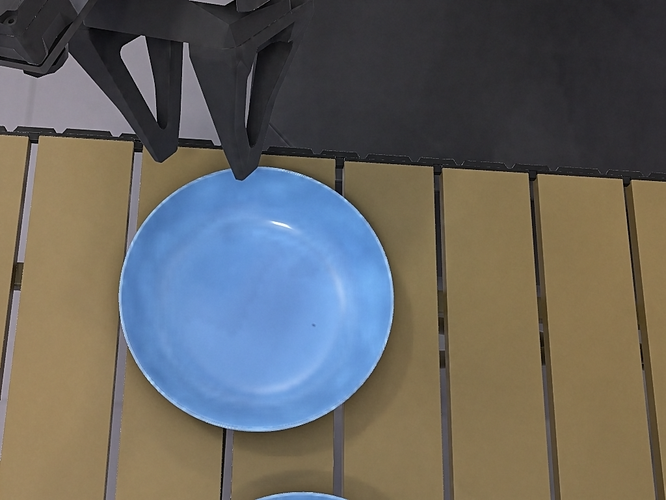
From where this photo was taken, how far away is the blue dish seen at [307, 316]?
48.6 cm.

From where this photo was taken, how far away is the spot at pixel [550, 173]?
53.5 cm.

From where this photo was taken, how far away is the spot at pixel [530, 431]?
48.4 cm.

